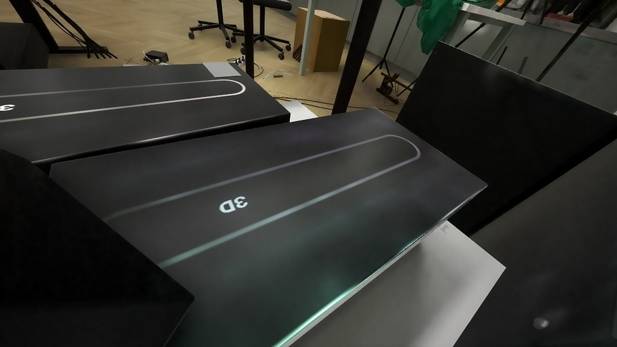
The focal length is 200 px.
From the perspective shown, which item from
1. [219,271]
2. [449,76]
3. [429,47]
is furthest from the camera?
[429,47]

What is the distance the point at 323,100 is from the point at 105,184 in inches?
65.54

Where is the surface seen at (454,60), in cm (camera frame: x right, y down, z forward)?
(38.6, -29.8, 53.3)

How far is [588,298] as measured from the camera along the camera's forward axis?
0.085 meters

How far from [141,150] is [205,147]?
0.089 ft

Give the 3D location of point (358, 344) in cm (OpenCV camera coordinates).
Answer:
(2.9, 10.1, 11.9)

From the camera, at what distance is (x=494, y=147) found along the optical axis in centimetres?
45.0

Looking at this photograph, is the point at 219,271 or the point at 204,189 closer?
the point at 219,271

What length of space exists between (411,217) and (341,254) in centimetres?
4.2

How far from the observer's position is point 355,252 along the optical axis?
0.256 feet

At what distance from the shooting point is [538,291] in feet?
0.373

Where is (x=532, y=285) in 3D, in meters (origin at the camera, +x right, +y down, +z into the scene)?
(0.136, 0.068, 0.123)

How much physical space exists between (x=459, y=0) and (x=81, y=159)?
123.5 cm

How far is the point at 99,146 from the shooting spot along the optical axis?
0.093 meters

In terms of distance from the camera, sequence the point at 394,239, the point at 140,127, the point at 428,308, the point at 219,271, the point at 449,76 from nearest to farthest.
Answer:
the point at 219,271 < the point at 394,239 < the point at 140,127 < the point at 428,308 < the point at 449,76

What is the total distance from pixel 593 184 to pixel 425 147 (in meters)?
0.205

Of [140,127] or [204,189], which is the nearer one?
[204,189]

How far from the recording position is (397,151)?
0.440ft

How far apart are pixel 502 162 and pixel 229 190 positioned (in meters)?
0.572

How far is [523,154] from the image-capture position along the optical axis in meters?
0.402

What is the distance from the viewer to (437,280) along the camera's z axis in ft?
0.511

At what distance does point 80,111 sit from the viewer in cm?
10.7

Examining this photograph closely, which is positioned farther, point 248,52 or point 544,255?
point 248,52
